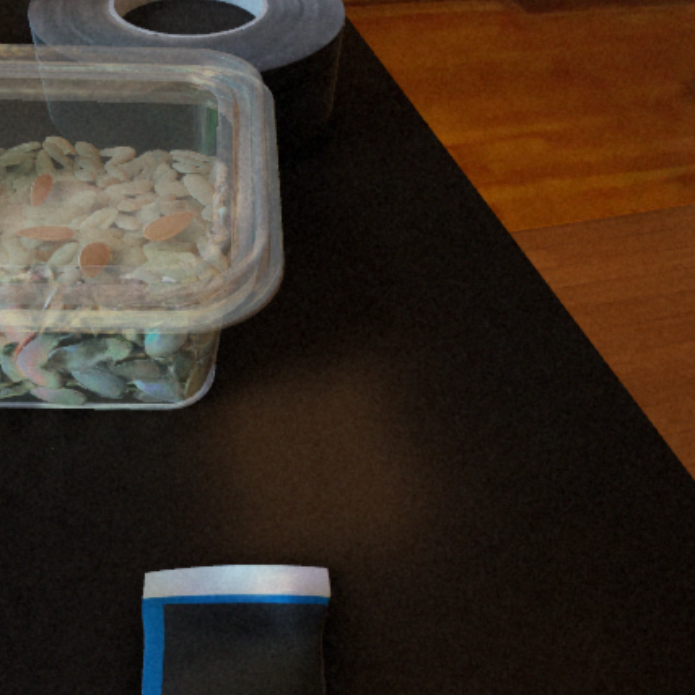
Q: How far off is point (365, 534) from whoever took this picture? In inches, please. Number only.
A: 7.4
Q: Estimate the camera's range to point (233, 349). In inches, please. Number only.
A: 9.1
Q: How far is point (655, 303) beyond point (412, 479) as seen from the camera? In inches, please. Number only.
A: 48.9
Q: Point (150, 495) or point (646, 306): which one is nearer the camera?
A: point (150, 495)
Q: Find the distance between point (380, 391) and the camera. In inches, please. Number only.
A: 8.9
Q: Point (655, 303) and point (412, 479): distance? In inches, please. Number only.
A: 54.6
